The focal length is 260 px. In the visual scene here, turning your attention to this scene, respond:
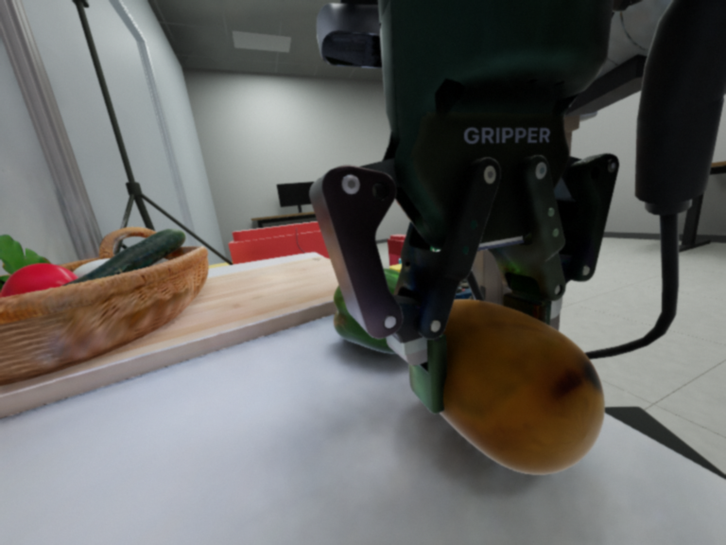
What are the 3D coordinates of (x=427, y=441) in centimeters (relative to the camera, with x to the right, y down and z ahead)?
(3.5, 9.1, 14.2)

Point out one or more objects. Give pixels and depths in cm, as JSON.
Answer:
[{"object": "yellow brown potato", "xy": [523, 368], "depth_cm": 9.2}, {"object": "wooden cutting board", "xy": [299, 299], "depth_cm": 34.7}, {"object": "brown wicker basket", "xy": [75, 332], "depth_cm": 22.2}]

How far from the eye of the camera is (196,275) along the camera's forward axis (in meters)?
0.392

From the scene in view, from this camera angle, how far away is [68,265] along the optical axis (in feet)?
1.460

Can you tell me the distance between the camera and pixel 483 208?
9.3 cm

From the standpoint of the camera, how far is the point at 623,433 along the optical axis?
13.3cm

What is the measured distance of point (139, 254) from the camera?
15.86 inches

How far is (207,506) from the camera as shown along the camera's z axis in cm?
12.1

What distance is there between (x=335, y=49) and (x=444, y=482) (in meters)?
0.262

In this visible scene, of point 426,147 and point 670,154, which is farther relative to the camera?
point 670,154

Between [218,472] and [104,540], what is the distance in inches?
1.74

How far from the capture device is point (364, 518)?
11.0 cm

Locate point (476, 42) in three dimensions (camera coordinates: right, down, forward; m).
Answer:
(0.031, -0.062, 0.071)

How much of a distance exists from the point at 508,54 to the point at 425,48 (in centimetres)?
2.3

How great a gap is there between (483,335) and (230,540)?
133mm

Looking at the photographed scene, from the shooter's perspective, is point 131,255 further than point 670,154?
Yes

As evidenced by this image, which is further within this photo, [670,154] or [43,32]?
[43,32]

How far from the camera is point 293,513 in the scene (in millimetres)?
114
